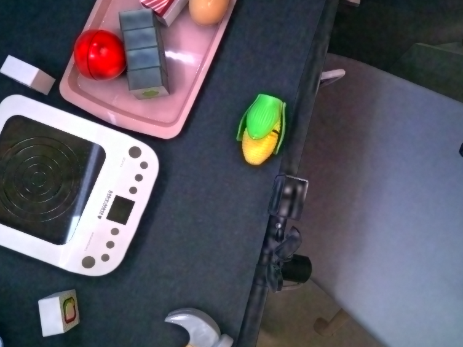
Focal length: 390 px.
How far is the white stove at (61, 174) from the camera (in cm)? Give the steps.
Physical size ~ 15.5 cm
Edges: (30, 256), (83, 118)
Size in pixels = sqrt((83 - 30)**2 + (256 - 118)**2) = 148 px
Distance = focal length * physical size / size in pixels = 390 * 15.5 / 148 = 40.8 cm
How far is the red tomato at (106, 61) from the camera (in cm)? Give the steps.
Physical size ~ 5.1 cm
Edges: (102, 30), (109, 79)
Size in pixels = sqrt((109 - 102)**2 + (79 - 30)**2) = 49 px
Distance = focal length * physical size / size in pixels = 390 * 5.1 / 49 = 40.6 cm
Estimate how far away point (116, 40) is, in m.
0.413
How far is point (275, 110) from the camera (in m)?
0.417
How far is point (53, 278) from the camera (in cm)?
43.2
